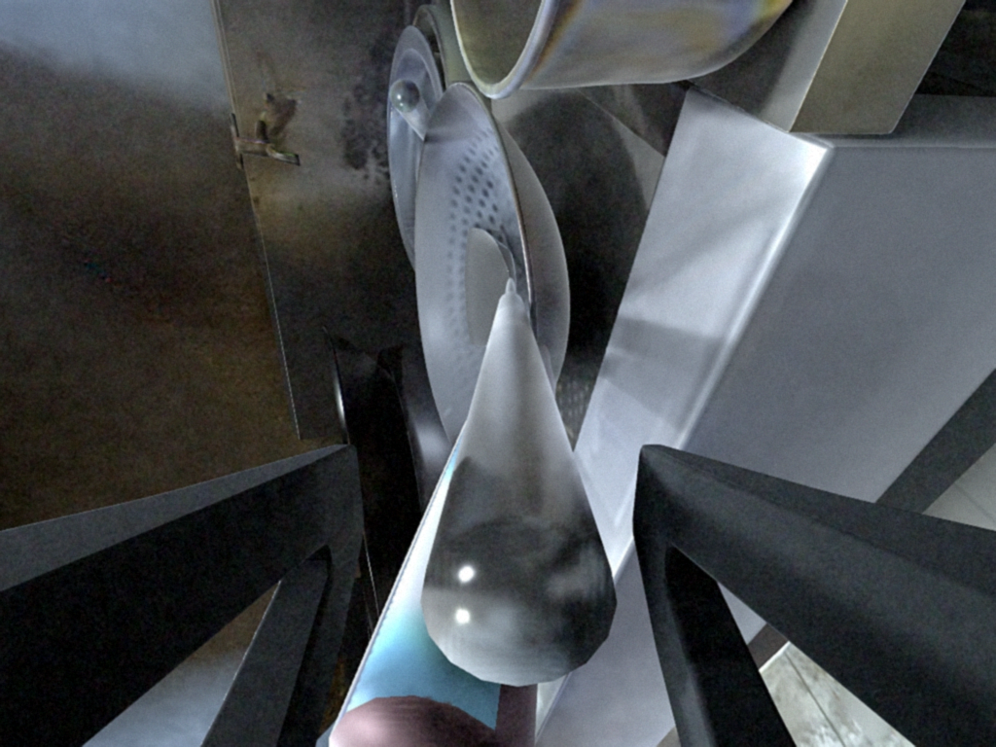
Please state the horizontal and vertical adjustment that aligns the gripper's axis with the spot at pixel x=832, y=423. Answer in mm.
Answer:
Shift 171 mm right and 84 mm down.
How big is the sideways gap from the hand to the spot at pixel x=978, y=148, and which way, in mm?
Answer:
Approximately 164 mm right.
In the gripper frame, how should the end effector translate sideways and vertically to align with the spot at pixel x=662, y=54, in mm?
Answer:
Shift 48 mm right and 71 mm up.
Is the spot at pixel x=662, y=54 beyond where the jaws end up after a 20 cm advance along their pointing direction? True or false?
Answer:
False
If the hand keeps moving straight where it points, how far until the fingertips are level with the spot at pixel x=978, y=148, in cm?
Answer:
About 13.6 cm.
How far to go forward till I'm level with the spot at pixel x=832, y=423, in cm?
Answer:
Approx. 18.8 cm.
